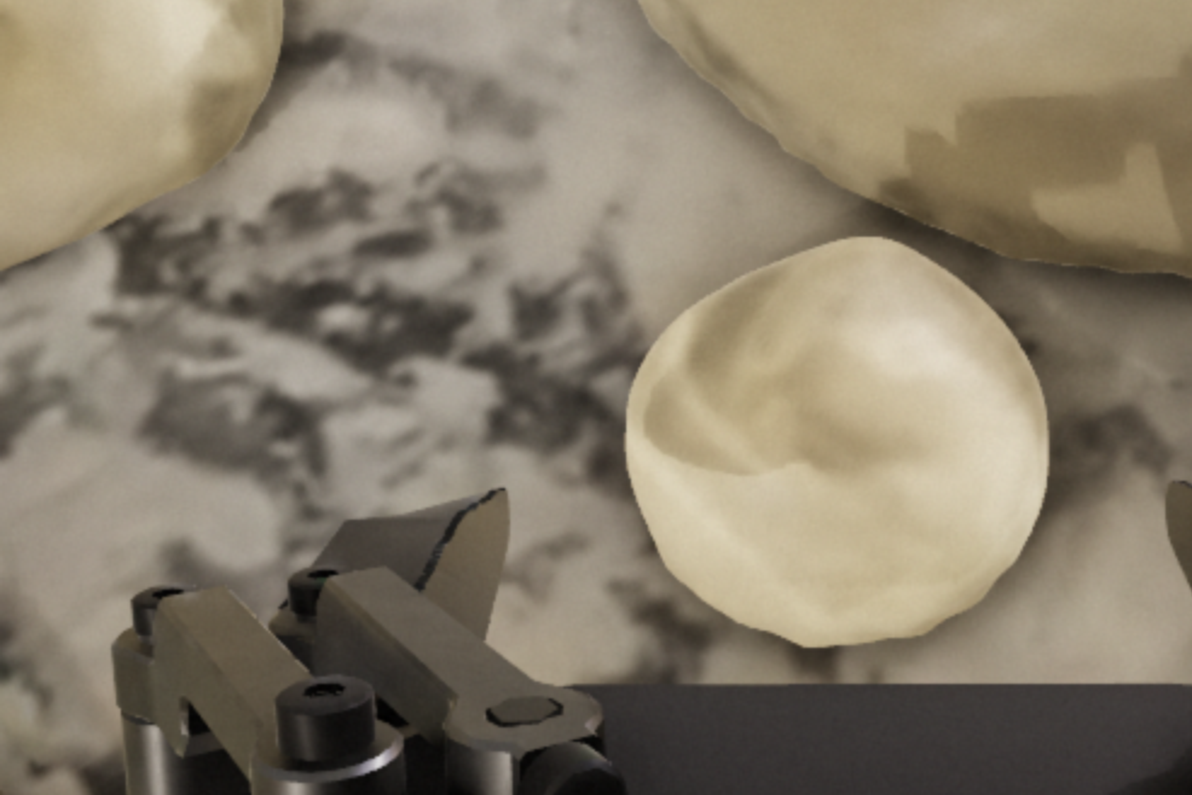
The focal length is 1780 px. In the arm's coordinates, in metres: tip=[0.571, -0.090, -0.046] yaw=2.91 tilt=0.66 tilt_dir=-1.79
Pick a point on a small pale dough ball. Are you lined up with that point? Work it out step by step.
Small pale dough ball: at (753, 424)
Spot straight below the gripper: (834, 523)
Error right in the picture ~ -0.010 m
Error up in the picture ~ 0.013 m
Picture right, in the arm's axes = (cos(yaw), sin(yaw)) = (cos(2.91), sin(2.91)) = (-0.973, 0.230)
Picture up, in the arm's axes = (-sin(yaw), cos(yaw)) = (-0.230, -0.973)
Move = error right * picture right + error up * picture up = -0.010 * (-0.973, 0.230) + 0.013 * (-0.230, -0.973) = (0.007, -0.015) m
New position = tip + move = (0.571, -0.090) + (0.007, -0.015) = (0.578, -0.105) m
Length of the move = sqrt(0.007**2 + (-0.015)**2) = 0.017 m
Lined up (within 0.02 m)? 0.017 < 0.02, so yes
